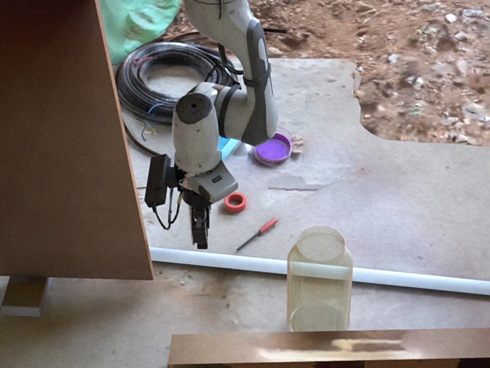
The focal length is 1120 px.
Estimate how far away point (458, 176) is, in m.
2.52
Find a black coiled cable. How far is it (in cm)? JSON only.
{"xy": [130, 97], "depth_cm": 268.7}
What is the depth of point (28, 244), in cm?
215.0
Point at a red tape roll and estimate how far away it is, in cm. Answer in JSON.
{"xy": [232, 210], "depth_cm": 243.6}
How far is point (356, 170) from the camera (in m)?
2.54
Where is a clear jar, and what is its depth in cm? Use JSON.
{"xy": [317, 277], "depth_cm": 204.2}
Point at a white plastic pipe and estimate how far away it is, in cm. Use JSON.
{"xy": [468, 288], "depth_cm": 225.8}
